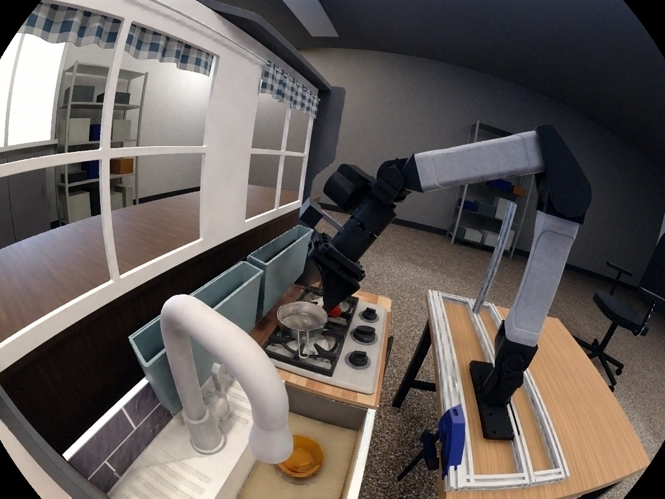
How far away from the viewer does the tap lever at (217,403) sit?
1: 27.1cm
2: 16.8cm

1

How far away from the viewer does point (186,225) sit?
1: 60.6cm
2: 92.0cm
3: 39.9cm

1

How far away from the viewer does the silver metal pot at (302,318) sit?
1: 99.3cm
2: 52.5cm

2

How far away from the viewer does point (524,472) sit?
1: 21.2cm
2: 39.5cm

1

How far away from the viewer does the tap spout at (264,403) sit?
1: 7.4cm
2: 13.6cm

2

How far away from the viewer does point (505,482) sit?
1: 20.5cm
2: 31.4cm
3: 13.4cm

1

